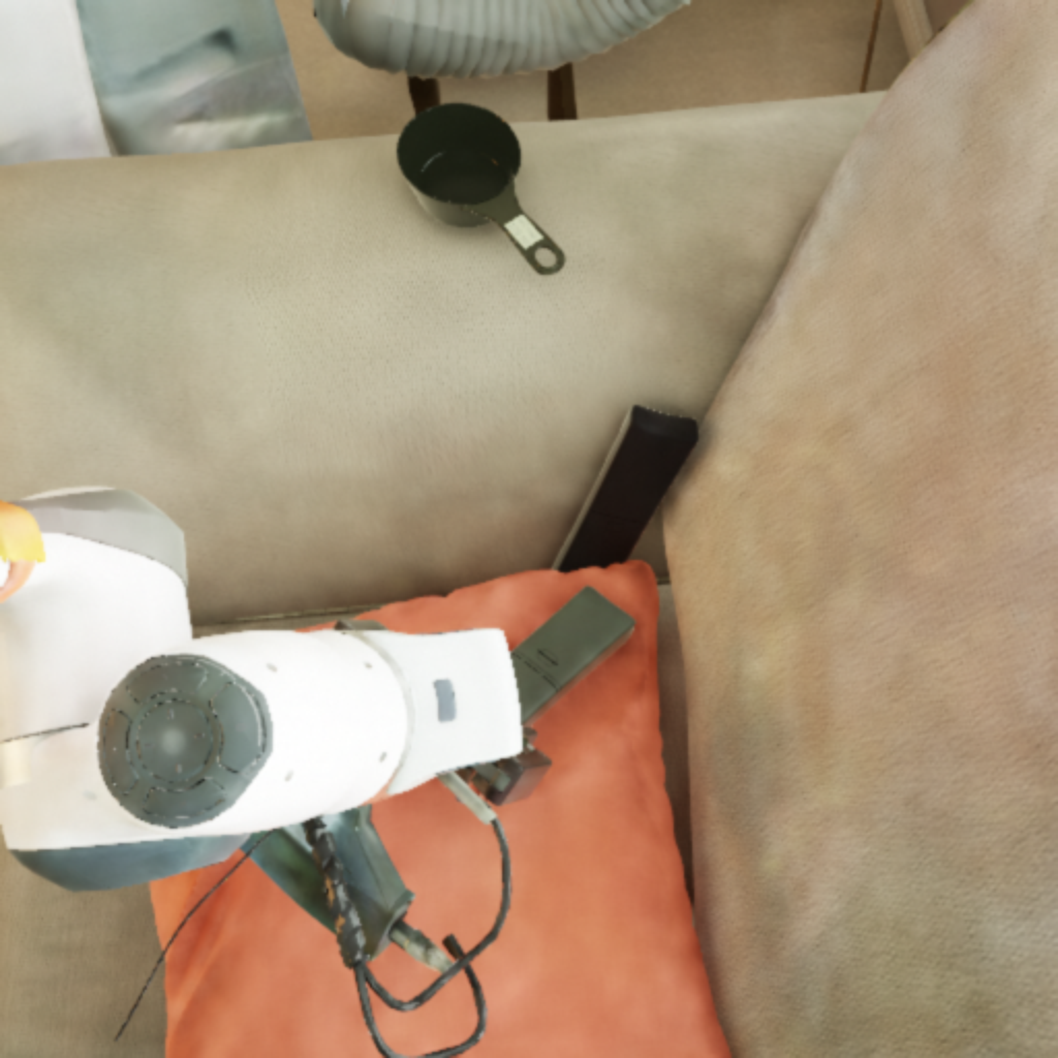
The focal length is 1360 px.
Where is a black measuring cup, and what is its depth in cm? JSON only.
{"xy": [470, 187], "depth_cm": 96.6}
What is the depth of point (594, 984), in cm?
79.3
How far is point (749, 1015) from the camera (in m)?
0.777
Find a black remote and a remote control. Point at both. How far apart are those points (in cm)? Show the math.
Black remote: pixel (658, 461), depth ≈ 94.6 cm
Remote control: pixel (594, 635), depth ≈ 93.7 cm
Offset in the image plane ≈ 12.8 cm
Depth offset = 94.6 − 93.7 = 0.9 cm
Straight-line distance = √(offset in the image plane² + depth offset²) = √(12.8² + 0.9²) = 12.8 cm
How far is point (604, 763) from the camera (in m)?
0.872
